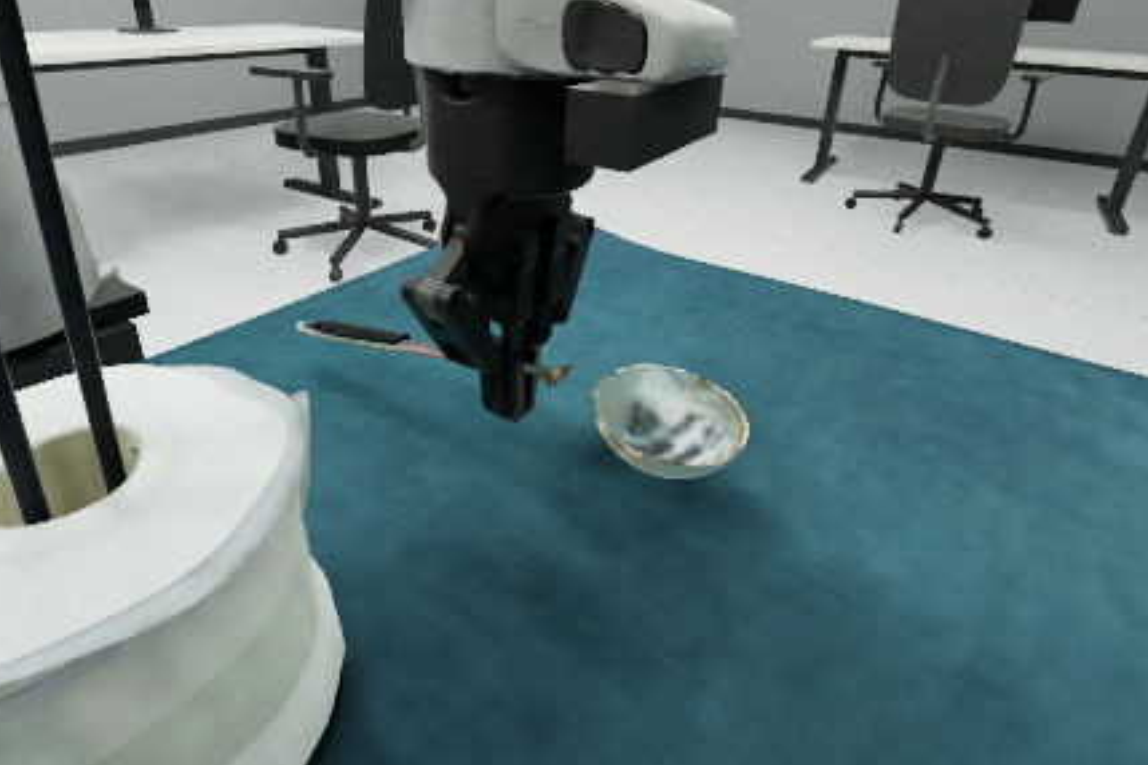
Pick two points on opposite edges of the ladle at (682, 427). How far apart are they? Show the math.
Real size ≈ 7.2 cm
Opposite edges: (591, 397), (741, 447)
Size in the image = √((741 - 591)² + (447 - 397)²) = 158 px
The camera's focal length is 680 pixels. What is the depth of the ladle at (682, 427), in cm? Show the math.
Depth = focal length × real size / size in the image = 680 × 7.2 / 158 = 31.0 cm
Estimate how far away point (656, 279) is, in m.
0.583
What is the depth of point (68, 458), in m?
0.204
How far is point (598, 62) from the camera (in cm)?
23.0
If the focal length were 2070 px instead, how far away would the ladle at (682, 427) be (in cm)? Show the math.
Depth = focal length × real size / size in the image = 2070 × 7.2 / 158 = 94.3 cm
